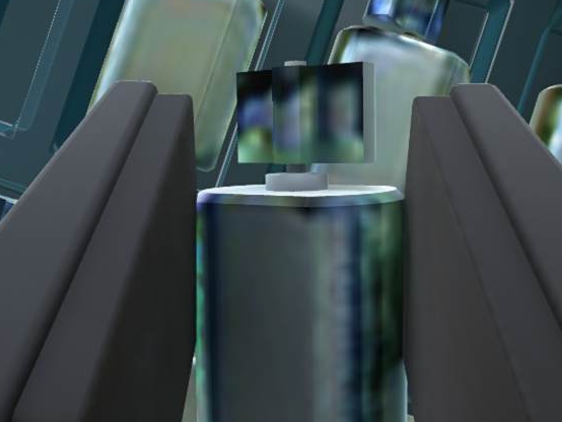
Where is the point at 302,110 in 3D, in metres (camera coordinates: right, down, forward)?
(0.002, -0.009, 0.073)

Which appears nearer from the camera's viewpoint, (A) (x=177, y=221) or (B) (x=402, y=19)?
(A) (x=177, y=221)

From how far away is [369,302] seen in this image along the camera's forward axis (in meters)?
0.068

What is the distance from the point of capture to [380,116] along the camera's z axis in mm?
109

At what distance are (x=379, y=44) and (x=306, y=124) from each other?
40 mm

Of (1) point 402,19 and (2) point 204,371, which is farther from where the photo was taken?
(1) point 402,19

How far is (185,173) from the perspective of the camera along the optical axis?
0.212 ft

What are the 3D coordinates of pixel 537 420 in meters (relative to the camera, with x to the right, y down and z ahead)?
(0.011, 0.009, 0.034)

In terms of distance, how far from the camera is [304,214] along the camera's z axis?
0.216 feet

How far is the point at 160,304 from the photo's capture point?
0.054m

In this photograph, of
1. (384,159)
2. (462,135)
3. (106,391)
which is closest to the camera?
(106,391)

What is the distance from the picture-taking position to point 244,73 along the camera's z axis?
3.08 inches

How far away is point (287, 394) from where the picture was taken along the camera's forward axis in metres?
0.068

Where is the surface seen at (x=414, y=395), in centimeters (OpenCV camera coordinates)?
(1.1, 1.5, 6.5)

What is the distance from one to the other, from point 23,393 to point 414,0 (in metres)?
0.093

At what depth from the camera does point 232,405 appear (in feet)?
0.237

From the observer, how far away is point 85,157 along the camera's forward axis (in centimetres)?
5.5

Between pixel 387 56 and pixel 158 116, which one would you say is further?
pixel 387 56

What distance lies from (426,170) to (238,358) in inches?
0.95

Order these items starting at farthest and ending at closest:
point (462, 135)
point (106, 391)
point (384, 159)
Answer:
point (384, 159) > point (462, 135) > point (106, 391)

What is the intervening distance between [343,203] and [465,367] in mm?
23

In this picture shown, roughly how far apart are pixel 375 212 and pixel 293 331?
1.2cm
